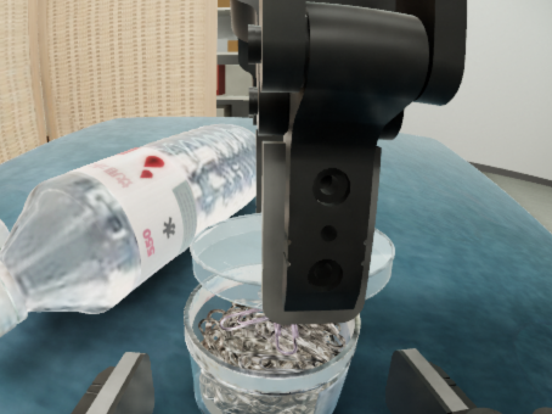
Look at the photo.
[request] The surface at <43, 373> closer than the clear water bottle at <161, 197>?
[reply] yes
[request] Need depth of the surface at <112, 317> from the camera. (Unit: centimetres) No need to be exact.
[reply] 15 cm
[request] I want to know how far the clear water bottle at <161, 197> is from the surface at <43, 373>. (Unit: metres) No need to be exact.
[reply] 0.10 m
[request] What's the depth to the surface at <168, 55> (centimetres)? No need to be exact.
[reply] 82 cm
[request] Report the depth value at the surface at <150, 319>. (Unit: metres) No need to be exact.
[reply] 0.15 m
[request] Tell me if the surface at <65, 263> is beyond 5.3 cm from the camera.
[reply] yes
